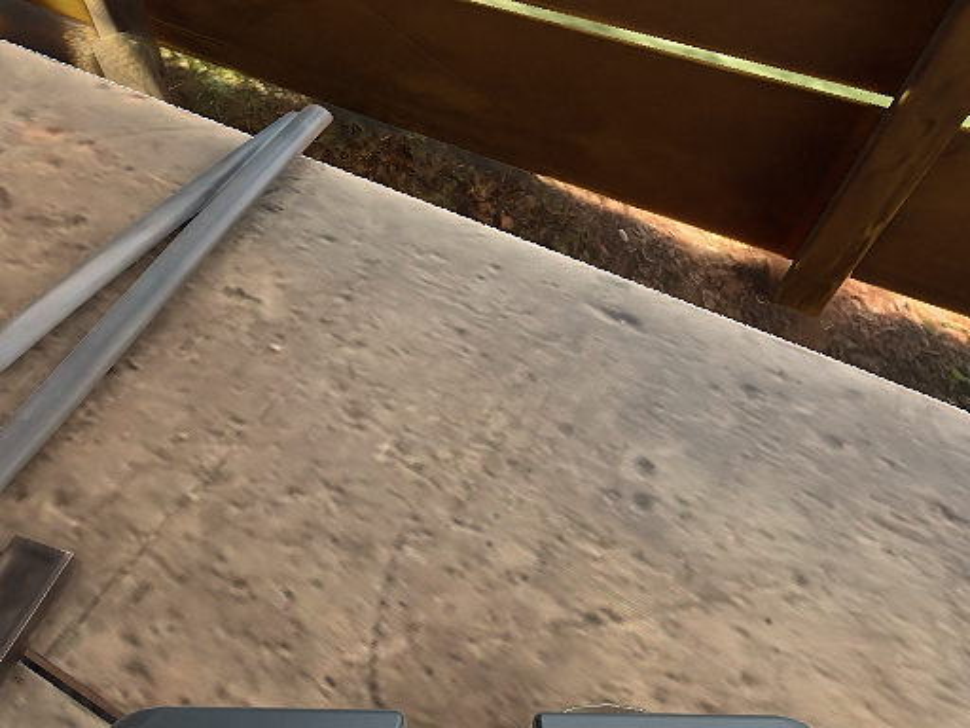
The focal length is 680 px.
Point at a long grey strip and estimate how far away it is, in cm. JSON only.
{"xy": [76, 387], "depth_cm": 33.2}
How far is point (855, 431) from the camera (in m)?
0.348
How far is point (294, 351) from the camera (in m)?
0.365
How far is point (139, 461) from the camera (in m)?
0.323
